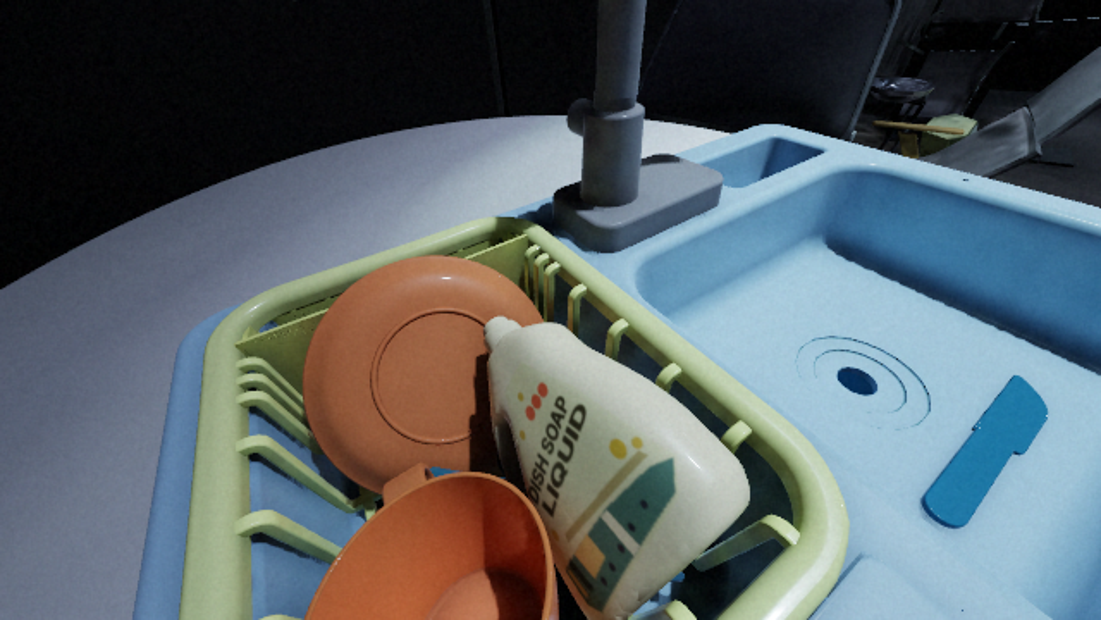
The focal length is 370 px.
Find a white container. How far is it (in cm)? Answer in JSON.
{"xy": [618, 515], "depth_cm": 8.8}
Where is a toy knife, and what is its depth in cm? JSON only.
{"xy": [952, 498], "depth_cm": 14.2}
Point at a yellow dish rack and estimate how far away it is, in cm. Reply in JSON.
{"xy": [281, 369], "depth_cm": 14.8}
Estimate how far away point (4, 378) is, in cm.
27.1
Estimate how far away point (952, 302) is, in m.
0.22
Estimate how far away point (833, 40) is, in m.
0.74
